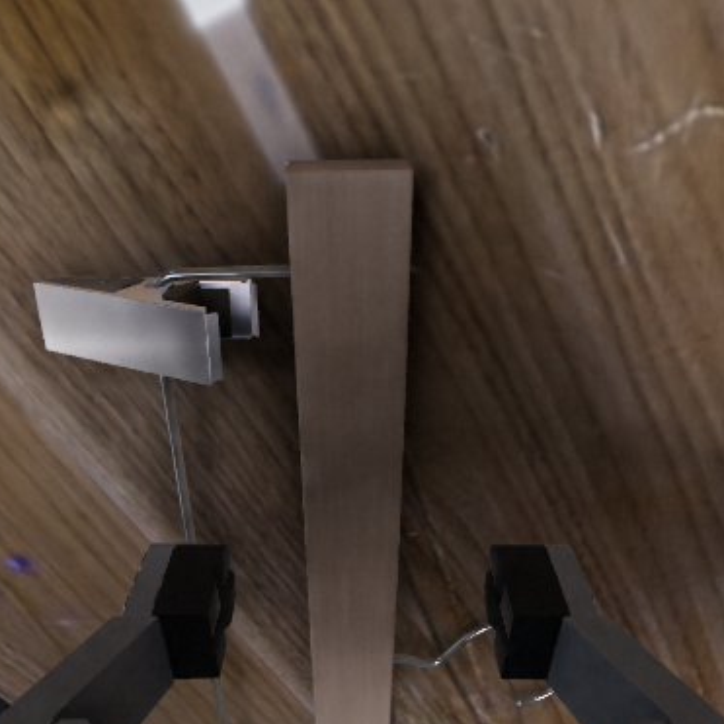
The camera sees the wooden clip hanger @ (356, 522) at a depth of 18 centimetres.
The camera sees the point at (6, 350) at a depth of 16 centimetres.
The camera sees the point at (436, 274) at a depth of 15 centimetres.
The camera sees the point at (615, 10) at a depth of 12 centimetres.
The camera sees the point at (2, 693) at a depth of 24 centimetres.
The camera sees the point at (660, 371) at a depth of 17 centimetres.
